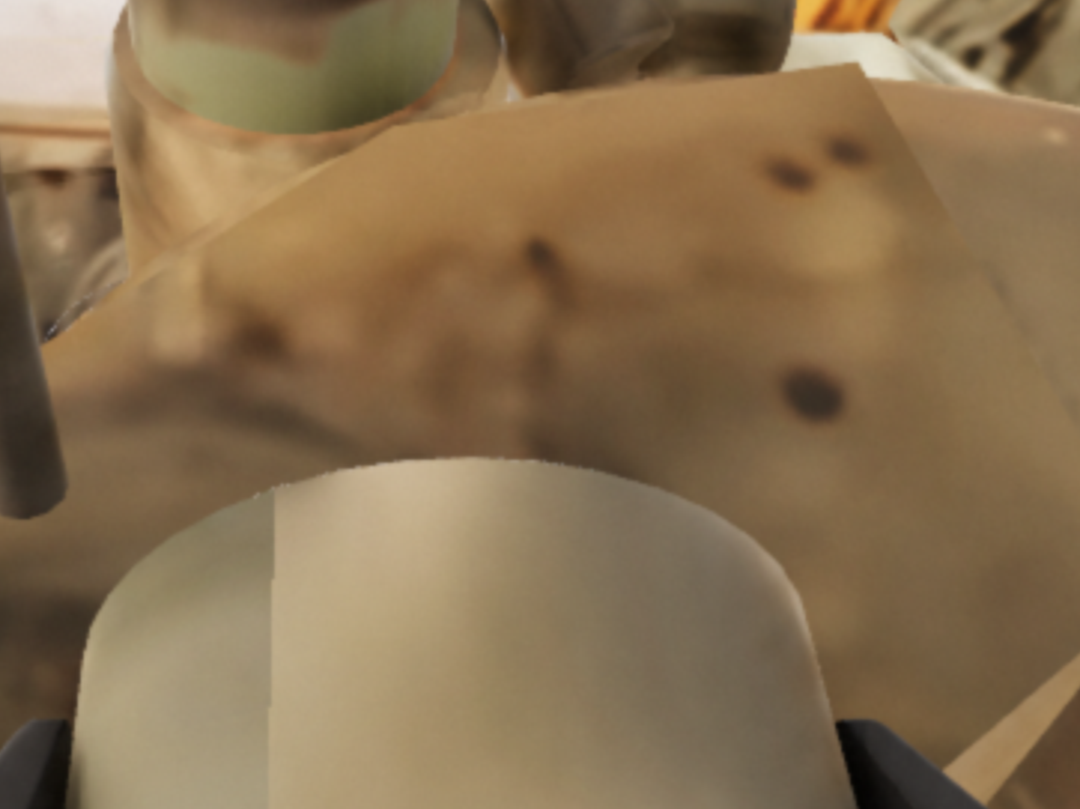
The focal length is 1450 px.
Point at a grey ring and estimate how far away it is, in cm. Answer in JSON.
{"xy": [466, 792], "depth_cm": 7.8}
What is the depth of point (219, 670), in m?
0.088
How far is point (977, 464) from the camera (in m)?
0.179
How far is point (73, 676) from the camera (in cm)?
16.3
